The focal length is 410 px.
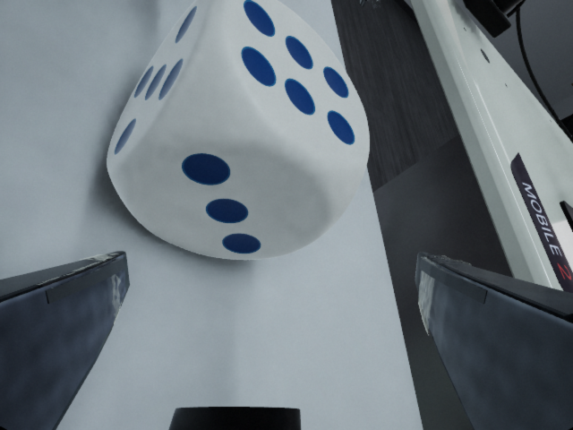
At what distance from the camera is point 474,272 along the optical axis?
0.095 m

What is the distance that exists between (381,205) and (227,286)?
41.6cm

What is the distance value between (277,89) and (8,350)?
0.332 ft

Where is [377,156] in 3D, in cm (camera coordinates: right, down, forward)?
(42.9, -27.7, 194.4)

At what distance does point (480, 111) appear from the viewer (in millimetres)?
356

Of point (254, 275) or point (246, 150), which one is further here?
point (254, 275)

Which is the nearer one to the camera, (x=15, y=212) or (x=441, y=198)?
(x=15, y=212)

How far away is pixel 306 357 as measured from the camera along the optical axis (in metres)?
0.208

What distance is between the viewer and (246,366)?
0.182 m

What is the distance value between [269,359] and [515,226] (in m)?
0.220

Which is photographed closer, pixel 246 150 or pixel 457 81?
pixel 246 150

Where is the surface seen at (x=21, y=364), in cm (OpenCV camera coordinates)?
(-5.0, 2.8, 7.7)

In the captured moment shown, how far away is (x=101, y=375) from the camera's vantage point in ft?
0.461

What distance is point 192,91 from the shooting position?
0.404 ft

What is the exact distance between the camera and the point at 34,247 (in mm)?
142

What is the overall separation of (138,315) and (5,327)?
0.286 feet

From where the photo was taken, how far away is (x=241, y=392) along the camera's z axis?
17.5 cm
